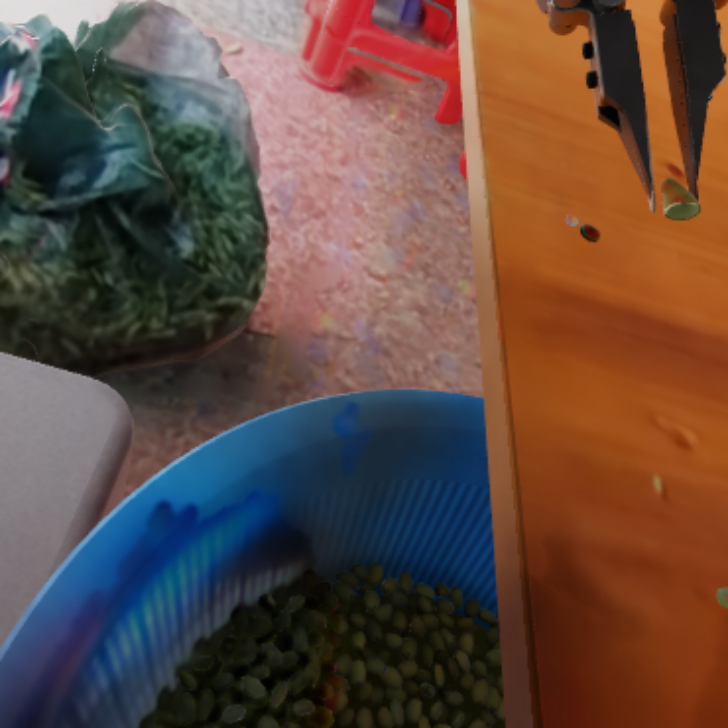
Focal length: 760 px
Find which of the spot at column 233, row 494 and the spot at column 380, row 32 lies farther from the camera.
The spot at column 380, row 32

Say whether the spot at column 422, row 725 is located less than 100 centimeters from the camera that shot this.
Yep

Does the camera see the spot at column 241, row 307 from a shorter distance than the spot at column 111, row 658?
Nope

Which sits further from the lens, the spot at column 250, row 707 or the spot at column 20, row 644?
The spot at column 250, row 707

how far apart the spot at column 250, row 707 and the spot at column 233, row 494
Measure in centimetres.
11.9 centimeters

